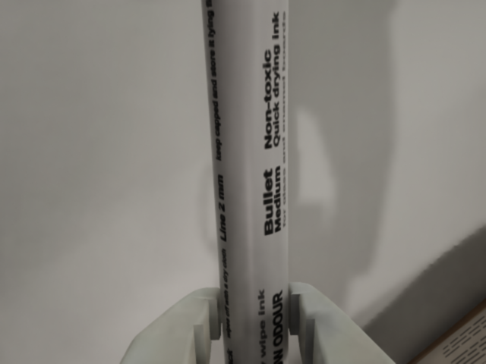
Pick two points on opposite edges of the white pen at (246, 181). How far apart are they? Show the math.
Actual span ≈ 1.5 cm
Opposite edges: (213, 181), (287, 181)
Apparent span = 287 − 213 = 74 px
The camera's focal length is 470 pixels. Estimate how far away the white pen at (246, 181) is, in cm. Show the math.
Distance = focal length × actual span / apparent span = 470 × 1.5 / 74 = 9.5 cm
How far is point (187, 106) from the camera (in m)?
0.184
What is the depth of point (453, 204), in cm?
19.6
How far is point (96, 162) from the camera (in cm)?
18.9
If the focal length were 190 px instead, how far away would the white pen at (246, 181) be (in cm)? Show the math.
Distance = focal length × actual span / apparent span = 190 × 1.5 / 74 = 3.9 cm
